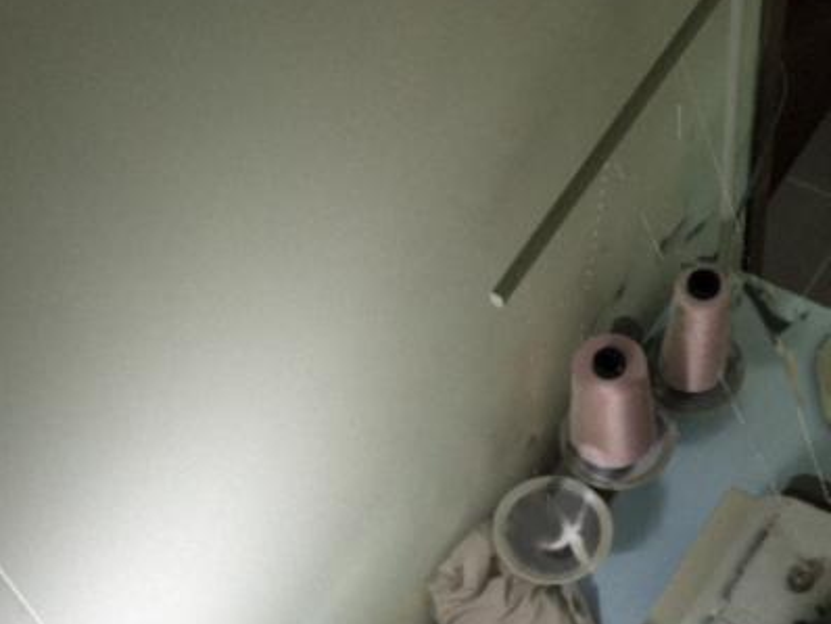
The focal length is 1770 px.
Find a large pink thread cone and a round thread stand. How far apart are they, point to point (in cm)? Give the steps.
Large pink thread cone: at (604, 412), depth ≈ 186.5 cm
Round thread stand: at (560, 516), depth ≈ 196.5 cm
Difference across the image ≈ 11.9 cm
Depth difference = 196.5 − 186.5 = 10.0 cm
Straight-line distance = √(difference across the image² + depth difference²) = √(11.9² + 10.0²) = 15.5 cm
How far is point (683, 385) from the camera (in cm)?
199.4
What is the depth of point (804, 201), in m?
3.107
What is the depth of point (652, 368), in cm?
204.0
